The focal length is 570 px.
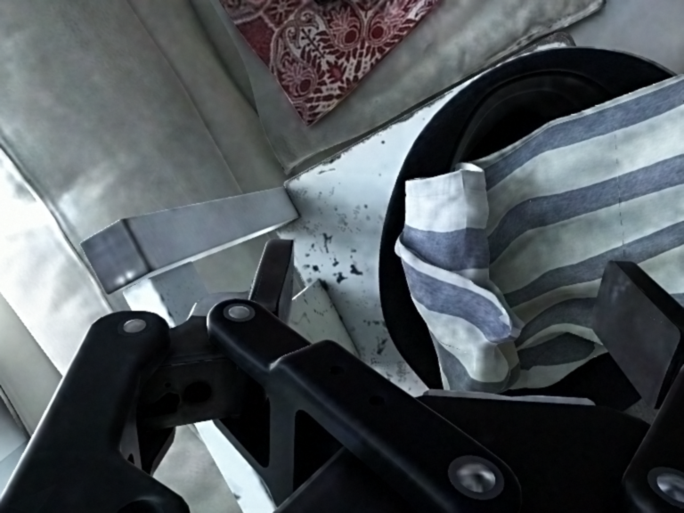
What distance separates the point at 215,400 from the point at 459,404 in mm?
48

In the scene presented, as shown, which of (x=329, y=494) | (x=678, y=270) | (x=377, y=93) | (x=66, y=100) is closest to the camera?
(x=329, y=494)

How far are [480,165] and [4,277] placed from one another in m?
0.42

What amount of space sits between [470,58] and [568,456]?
0.61 m

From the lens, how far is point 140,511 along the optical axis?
0.07m

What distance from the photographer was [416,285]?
340 mm

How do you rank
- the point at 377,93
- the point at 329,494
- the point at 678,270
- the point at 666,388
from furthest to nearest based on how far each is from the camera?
1. the point at 377,93
2. the point at 678,270
3. the point at 666,388
4. the point at 329,494

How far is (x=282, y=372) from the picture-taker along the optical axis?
0.09 meters

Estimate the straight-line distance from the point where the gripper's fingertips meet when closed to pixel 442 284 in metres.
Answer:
0.17

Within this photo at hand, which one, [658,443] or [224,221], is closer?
[658,443]

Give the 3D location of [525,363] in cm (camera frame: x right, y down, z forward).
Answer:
(13.6, 8.0, 42.4)

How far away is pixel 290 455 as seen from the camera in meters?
0.10

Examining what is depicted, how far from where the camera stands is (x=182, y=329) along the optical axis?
115 millimetres

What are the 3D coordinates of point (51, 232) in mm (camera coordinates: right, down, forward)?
(-251, -20, 492)

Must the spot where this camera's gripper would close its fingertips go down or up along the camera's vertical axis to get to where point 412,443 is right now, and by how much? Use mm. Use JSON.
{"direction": "down", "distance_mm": 24}

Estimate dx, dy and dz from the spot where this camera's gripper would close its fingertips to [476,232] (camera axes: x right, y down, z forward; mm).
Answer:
(50, -15, 165)

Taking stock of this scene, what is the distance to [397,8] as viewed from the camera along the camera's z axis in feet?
1.94

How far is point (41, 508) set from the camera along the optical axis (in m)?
0.07

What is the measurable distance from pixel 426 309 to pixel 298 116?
1.334ft

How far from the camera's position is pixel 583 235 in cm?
34.4

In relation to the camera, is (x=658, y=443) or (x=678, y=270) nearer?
(x=658, y=443)

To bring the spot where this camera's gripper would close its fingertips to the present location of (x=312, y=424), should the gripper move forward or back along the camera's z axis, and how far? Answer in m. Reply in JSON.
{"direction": "back", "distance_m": 0.075}

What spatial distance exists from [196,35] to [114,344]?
2.282 ft

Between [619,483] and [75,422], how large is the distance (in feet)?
0.26

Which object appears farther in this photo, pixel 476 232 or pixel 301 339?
pixel 476 232

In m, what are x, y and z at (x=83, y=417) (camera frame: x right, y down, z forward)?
(-0.037, 0.023, 0.082)

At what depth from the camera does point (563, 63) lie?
31.6cm
